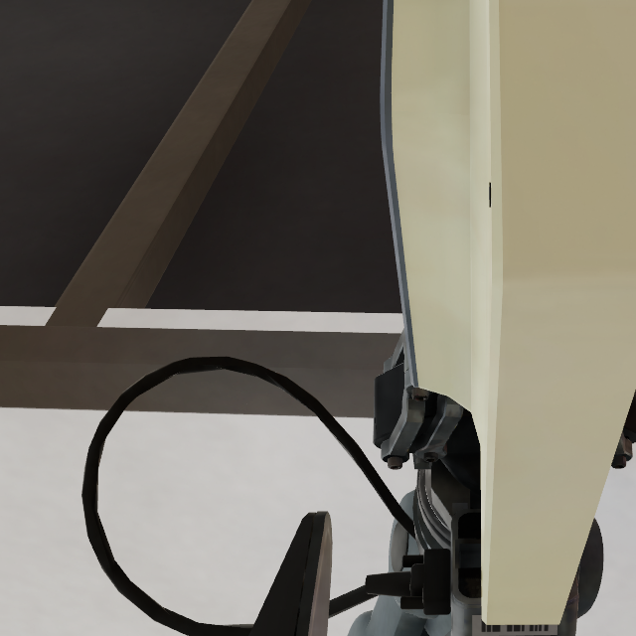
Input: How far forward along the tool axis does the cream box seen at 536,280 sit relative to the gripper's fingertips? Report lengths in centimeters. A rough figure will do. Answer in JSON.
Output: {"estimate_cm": 2}
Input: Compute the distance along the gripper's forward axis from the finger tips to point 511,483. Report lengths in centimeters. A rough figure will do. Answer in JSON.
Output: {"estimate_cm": 5}
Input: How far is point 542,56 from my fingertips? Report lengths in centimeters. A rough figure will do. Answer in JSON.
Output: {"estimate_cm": 6}
